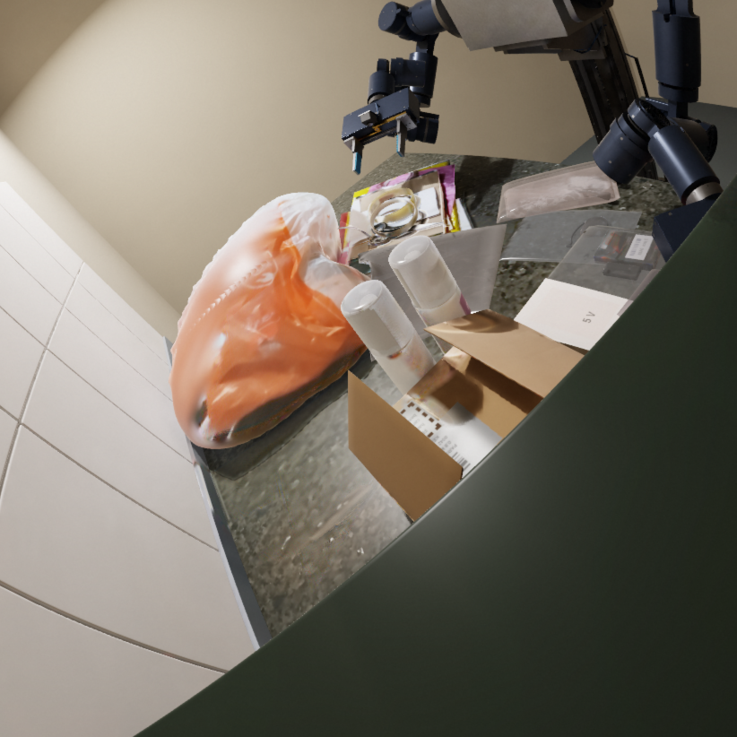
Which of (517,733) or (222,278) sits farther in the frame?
(222,278)

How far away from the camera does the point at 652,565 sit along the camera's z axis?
121mm

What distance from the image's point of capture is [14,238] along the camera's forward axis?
2.179ft

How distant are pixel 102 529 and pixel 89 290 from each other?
693 millimetres

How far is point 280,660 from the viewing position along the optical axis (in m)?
0.165

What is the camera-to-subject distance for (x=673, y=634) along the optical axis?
103 millimetres

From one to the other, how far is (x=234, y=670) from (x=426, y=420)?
0.318 meters

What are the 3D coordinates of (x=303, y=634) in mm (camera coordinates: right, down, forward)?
(-26, 109, 169)

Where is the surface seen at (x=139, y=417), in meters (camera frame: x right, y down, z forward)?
(-0.349, 0.071, 0.653)

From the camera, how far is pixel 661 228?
41.9 cm

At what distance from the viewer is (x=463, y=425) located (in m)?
0.428

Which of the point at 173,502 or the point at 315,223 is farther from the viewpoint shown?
the point at 315,223

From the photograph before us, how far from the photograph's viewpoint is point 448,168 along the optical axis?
3.064 ft

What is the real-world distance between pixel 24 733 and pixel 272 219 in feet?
2.598

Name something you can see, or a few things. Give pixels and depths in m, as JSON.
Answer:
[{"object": "white spray bottle", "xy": [408, 374], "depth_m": 0.494}]

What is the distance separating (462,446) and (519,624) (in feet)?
0.930

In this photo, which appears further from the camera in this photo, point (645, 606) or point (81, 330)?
point (81, 330)

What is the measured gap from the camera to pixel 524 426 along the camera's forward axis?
183mm
